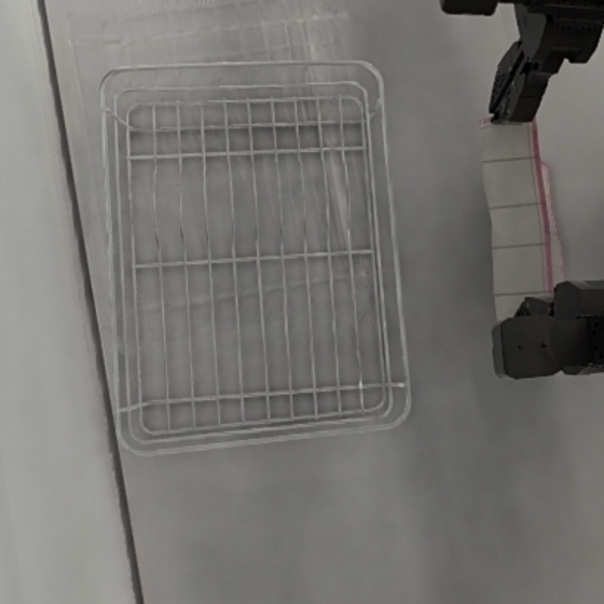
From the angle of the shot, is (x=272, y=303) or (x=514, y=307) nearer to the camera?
(x=514, y=307)

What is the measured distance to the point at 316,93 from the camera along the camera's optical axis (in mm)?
1063

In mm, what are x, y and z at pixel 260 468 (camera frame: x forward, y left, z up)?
(1034, 46, -188)

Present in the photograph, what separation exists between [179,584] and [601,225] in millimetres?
651

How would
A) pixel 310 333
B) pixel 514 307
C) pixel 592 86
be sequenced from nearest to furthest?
pixel 514 307 → pixel 310 333 → pixel 592 86

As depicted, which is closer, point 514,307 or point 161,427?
point 514,307

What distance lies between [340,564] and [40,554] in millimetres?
460

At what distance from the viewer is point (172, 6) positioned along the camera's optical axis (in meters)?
1.06

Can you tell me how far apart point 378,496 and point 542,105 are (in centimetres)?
51.6

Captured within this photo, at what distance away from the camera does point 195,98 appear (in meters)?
1.05

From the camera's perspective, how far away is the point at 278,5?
3.496 ft

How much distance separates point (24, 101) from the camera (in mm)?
873

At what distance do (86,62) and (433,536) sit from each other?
0.68m

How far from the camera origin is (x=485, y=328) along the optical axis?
1.06 metres

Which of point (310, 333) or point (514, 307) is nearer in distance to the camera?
point (514, 307)

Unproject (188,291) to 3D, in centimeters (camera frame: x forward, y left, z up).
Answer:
(103.9, 13.0, 1.3)

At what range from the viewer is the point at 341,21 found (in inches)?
42.13

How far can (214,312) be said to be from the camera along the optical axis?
1.04 m

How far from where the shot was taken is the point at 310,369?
1.04 meters

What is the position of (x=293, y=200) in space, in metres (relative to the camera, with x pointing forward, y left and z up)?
(1.054, 0.010, 0.121)

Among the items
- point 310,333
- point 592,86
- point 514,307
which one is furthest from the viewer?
point 592,86

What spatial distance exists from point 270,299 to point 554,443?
0.38m

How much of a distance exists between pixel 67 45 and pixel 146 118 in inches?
4.95
